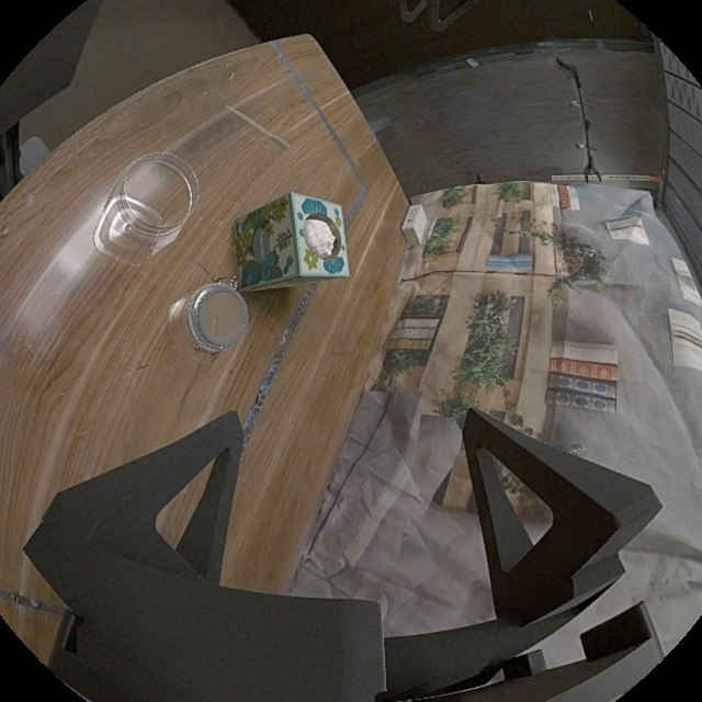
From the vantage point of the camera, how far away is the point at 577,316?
508 millimetres

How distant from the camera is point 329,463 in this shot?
0.624 metres

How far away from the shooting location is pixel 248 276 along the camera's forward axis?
41.2 centimetres

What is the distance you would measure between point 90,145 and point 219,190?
215 millimetres

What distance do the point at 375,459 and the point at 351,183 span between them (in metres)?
0.647

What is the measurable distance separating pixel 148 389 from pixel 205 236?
22.5 centimetres

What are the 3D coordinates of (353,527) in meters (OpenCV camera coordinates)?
(0.005, 0.349, 0.532)

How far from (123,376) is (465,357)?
1.981 ft

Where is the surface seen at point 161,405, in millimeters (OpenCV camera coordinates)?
(-244, 70, 334)

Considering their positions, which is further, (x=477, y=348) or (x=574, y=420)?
(x=477, y=348)

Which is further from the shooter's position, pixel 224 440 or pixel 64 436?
pixel 64 436

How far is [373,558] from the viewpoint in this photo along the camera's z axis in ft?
1.561

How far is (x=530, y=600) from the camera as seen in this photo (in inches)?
2.06

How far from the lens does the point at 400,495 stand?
548mm

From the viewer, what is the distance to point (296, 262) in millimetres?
355

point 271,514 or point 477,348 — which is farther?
point 477,348

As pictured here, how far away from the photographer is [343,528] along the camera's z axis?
543 mm
